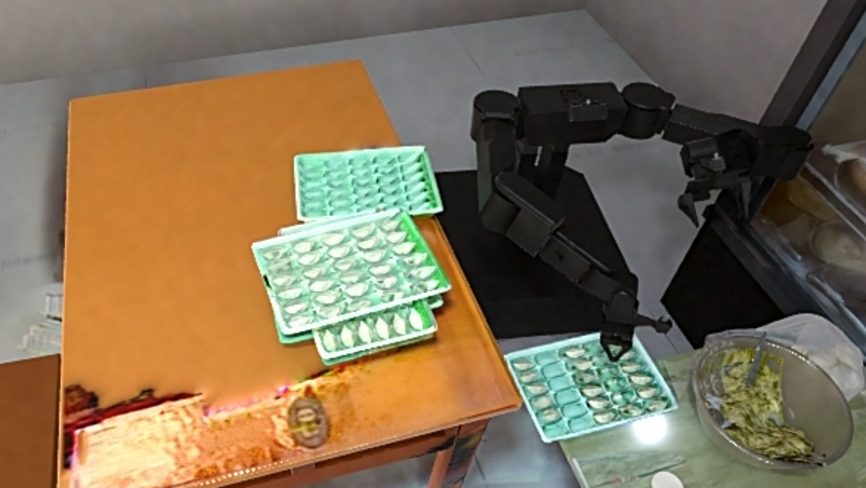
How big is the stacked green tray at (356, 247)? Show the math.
Actual size ~ 33.2 cm
Edge pixels: (267, 289), (428, 245)
Size in the image = sqrt((428 - 267)**2 + (289 - 245)**2) = 167 px
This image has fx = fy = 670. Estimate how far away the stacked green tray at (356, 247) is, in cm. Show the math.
Distance = focal length * actual size / size in the image = 670 * 33.2 / 167 = 133.2 cm
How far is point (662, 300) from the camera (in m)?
2.360
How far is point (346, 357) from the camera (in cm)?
128.3
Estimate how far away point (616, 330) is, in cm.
143.0
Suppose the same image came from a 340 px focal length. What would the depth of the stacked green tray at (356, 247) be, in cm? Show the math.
Distance = focal length * actual size / size in the image = 340 * 33.2 / 167 = 67.6 cm
